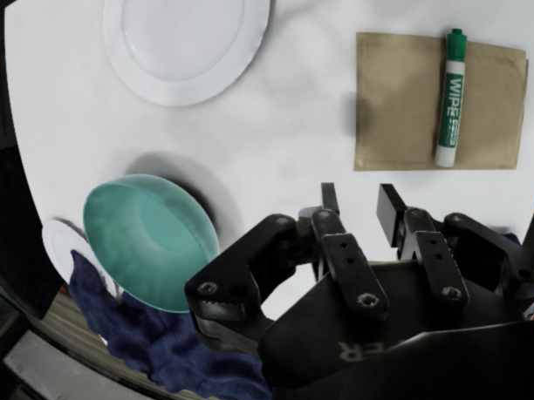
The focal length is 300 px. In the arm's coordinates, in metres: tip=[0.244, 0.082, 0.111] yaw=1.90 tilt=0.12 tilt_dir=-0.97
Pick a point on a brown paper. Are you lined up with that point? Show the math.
Brown paper: pixel (376, 166)
Spot straight below the gripper: (351, 146)
Offset right in the picture ~ 0.025 m
Offset up in the picture ~ -0.017 m
Picture right, in the arm's axes = (cos(yaw), sin(yaw)) = (cos(1.90), sin(1.90)) = (-0.323, 0.946)
Picture up, in the arm's axes = (-sin(yaw), cos(yaw)) = (-0.946, -0.323)
Move = offset right * picture right + offset up * picture up = 0.025 * (-0.323, 0.946) + (-0.017) * (-0.946, -0.323) = (0.008, 0.029) m
Target = tip + move = (0.244, 0.082) + (0.008, 0.029) = (0.252, 0.111) m
Distance to move = sqrt(0.008**2 + 0.029**2) = 0.030 m
Lined up (within 0.02 m)? 0.030 >= 0.02, so no
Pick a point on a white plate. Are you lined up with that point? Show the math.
White plate: pixel (165, 38)
Spot straight below the gripper: (351, 146)
Offset right in the picture ~ -0.181 m
Offset up in the picture ~ 0.104 m
Picture right, in the arm's axes = (cos(yaw), sin(yaw)) = (cos(1.90), sin(1.90)) = (-0.323, 0.946)
Picture up, in the arm's axes = (-sin(yaw), cos(yaw)) = (-0.946, -0.323)
Move = offset right * picture right + offset up * picture up = -0.181 * (-0.323, 0.946) + 0.104 * (-0.946, -0.323) = (-0.040, -0.205) m
Target = tip + move = (0.244, 0.082) + (-0.040, -0.205) = (0.204, -0.123) m
Distance to move = sqrt((-0.040)**2 + (-0.205)**2) = 0.209 m
Lined up (within 0.02 m)? 0.209 >= 0.02, so no
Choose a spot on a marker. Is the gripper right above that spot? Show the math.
Marker: pixel (448, 120)
Spot straight below the gripper: (351, 146)
Offset right in the picture ~ 0.081 m
Offset up in the picture ~ 0.035 m
Picture right, in the arm's axes = (cos(yaw), sin(yaw)) = (cos(1.90), sin(1.90)) = (-0.323, 0.946)
Picture up, in the arm's axes = (-sin(yaw), cos(yaw)) = (-0.946, -0.323)
Move = offset right * picture right + offset up * picture up = 0.081 * (-0.323, 0.946) + 0.035 * (-0.946, -0.323) = (-0.059, 0.065) m
Target = tip + move = (0.244, 0.082) + (-0.059, 0.065) = (0.185, 0.147) m
Distance to move = sqrt((-0.059)**2 + 0.065**2) = 0.088 m
Lined up (within 0.02 m)? 0.088 >= 0.02, so no
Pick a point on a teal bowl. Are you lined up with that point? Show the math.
Teal bowl: pixel (121, 220)
Spot straight below the gripper: (351, 146)
Offset right in the picture ~ -0.273 m
Offset up in the picture ~ -0.102 m
Picture right, in the arm's axes = (cos(yaw), sin(yaw)) = (cos(1.90), sin(1.90)) = (-0.323, 0.946)
Picture up, in the arm's axes = (-sin(yaw), cos(yaw)) = (-0.946, -0.323)
Move = offset right * picture right + offset up * picture up = -0.273 * (-0.323, 0.946) + (-0.102) * (-0.946, -0.323) = (0.185, -0.225) m
Target = tip + move = (0.244, 0.082) + (0.185, -0.225) = (0.429, -0.143) m
Distance to move = sqrt(0.185**2 + (-0.225)**2) = 0.291 m
Lined up (within 0.02 m)? 0.291 >= 0.02, so no
